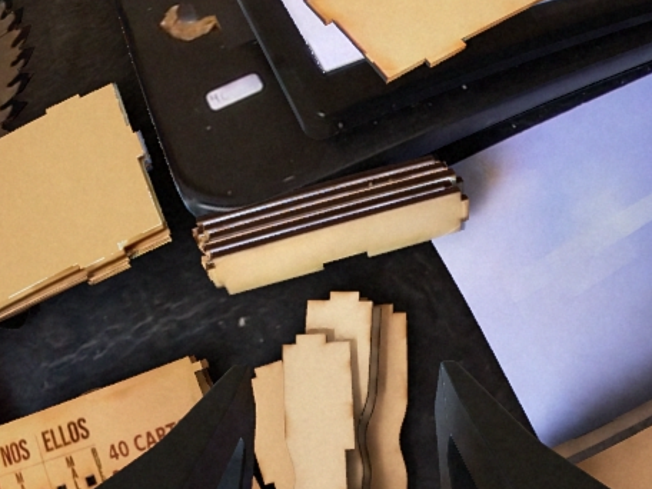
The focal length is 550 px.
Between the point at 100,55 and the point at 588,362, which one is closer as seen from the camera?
the point at 588,362

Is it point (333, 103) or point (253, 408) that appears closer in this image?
point (253, 408)

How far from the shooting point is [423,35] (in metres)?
0.182

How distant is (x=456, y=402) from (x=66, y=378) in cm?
15.4

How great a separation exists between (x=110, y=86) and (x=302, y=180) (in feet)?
0.328

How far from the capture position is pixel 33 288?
17.5 centimetres

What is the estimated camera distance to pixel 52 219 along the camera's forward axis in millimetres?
187

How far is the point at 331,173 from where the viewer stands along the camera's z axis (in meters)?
0.185

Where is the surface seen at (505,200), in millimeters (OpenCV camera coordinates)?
(66, -16, 195)

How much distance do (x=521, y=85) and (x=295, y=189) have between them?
0.093 meters

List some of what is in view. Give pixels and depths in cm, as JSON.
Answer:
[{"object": "wooden strip", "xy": [381, 455], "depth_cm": 16.9}, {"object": "plain board", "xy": [96, 176], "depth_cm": 19.5}]

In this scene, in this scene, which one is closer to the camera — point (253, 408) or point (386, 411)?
point (253, 408)

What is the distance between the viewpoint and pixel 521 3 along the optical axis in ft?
0.609

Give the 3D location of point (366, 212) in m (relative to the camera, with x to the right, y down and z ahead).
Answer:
(0.013, -0.010, 0.179)

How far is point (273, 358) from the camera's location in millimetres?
184

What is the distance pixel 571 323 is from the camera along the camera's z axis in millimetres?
180

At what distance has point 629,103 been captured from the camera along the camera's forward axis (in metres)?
0.206

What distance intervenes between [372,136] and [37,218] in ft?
0.414
